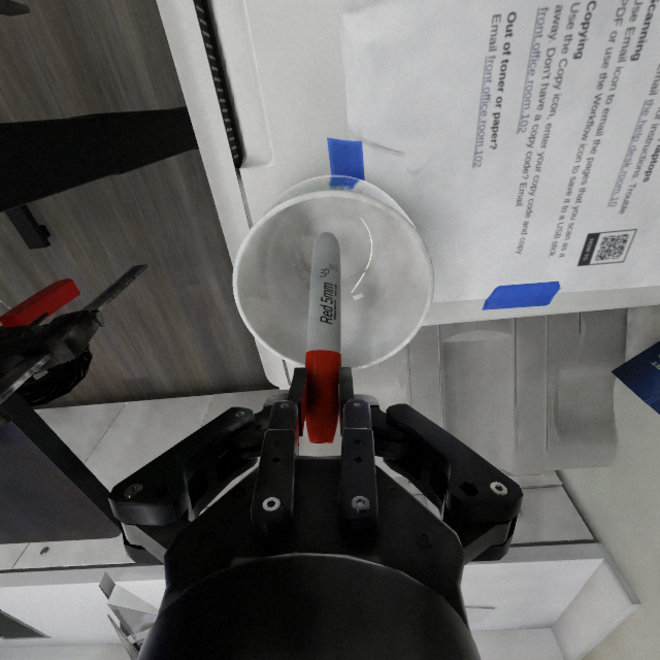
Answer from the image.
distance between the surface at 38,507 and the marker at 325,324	31 centimeters
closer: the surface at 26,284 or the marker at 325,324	the marker at 325,324
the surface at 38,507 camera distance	29 centimeters
